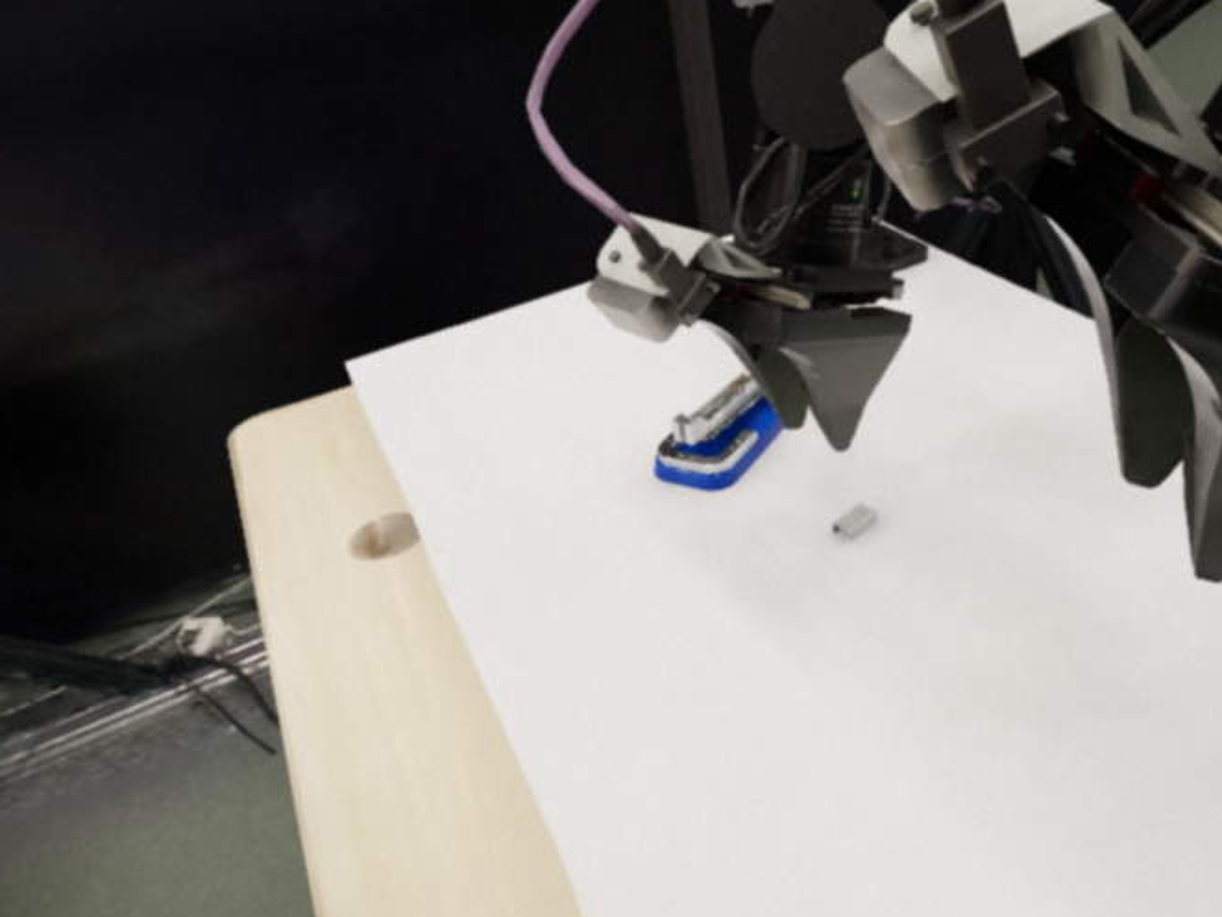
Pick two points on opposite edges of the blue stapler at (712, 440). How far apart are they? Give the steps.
Actual size ~ 5.3 cm
Endpoints: (694, 412), (739, 480)
Size in pixels = sqrt((739 - 694)**2 + (480 - 412)**2) = 82 px
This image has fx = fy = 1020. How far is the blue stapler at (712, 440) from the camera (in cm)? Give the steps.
Depth = focal length * actual size / size in pixels = 1020 * 5.3 / 82 = 65.9 cm
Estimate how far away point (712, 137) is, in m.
1.53
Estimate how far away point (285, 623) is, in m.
0.62
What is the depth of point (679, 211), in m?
1.91
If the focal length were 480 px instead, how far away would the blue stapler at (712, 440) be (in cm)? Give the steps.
Depth = focal length * actual size / size in pixels = 480 * 5.3 / 82 = 31.0 cm
